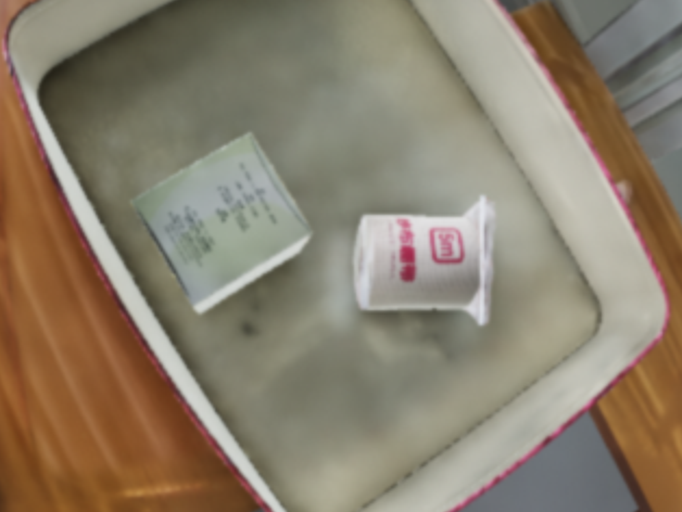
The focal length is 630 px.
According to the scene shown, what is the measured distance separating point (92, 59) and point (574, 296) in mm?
256

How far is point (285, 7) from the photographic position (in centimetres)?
28.9

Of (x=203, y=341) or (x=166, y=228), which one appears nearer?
(x=166, y=228)

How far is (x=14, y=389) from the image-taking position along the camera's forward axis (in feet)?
0.81

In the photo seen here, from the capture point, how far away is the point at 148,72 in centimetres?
27.4

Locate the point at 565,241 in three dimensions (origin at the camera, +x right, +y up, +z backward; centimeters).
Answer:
(10.9, 0.8, -29.4)

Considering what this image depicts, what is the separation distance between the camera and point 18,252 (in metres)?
0.26

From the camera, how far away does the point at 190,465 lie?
0.837ft

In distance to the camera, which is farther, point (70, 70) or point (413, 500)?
point (70, 70)

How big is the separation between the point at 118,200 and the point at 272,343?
9.2 centimetres

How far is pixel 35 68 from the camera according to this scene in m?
0.25

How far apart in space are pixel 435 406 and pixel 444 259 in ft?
0.24

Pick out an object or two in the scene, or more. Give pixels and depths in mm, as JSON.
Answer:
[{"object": "green medicine carton", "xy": [218, 239], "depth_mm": 223}]

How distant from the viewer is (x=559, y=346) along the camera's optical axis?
0.939 feet

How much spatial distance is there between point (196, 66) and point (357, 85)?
75mm

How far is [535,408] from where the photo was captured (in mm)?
253

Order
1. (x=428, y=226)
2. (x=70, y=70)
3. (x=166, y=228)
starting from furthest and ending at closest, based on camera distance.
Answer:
(x=70, y=70)
(x=428, y=226)
(x=166, y=228)

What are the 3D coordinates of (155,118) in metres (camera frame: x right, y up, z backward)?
(-0.084, 0.062, -0.271)
